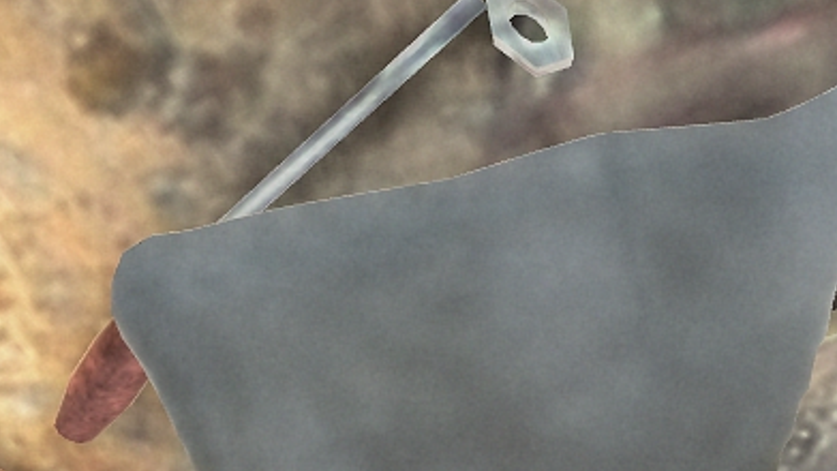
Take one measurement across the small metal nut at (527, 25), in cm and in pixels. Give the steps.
True size ≈ 1.7 cm
Edges: (492, 32), (567, 18)
Apparent size = sqrt((567 - 492)^2 + (32 - 18)^2) = 76 px
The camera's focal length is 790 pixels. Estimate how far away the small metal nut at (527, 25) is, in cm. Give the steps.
Depth = focal length * true size / apparent size = 790 * 1.7 / 76 = 17.7 cm
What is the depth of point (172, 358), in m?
0.073
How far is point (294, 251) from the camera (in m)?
0.071
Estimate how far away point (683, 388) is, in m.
0.079
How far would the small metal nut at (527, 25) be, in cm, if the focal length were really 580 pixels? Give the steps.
Depth = focal length * true size / apparent size = 580 * 1.7 / 76 = 13.0 cm
